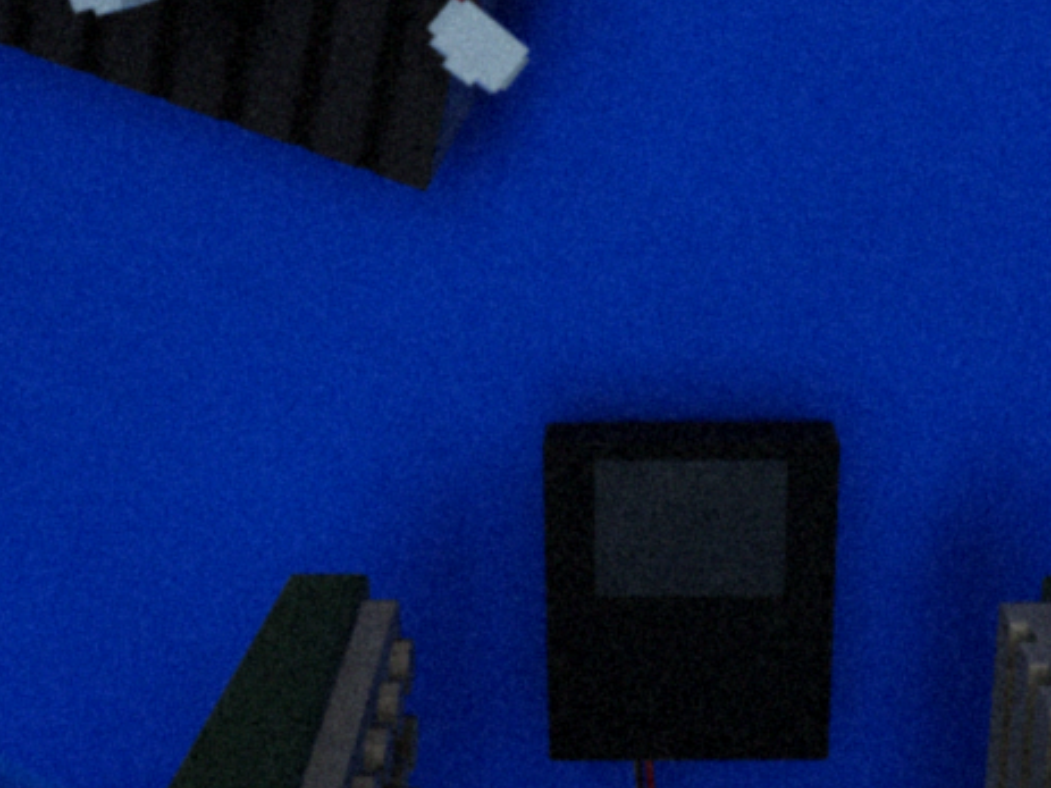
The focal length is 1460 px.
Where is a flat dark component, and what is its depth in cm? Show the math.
Pixel: (668, 532)
Opposite edges: (547, 682), (830, 682)
Apparent size = 830 - 547 = 283 px
Actual size ≈ 2.5 cm
Depth = focal length · actual size / apparent size = 1460 · 2.5 / 283 = 12.9 cm
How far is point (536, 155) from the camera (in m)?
0.121
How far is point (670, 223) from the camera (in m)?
0.123
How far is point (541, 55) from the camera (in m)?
0.119
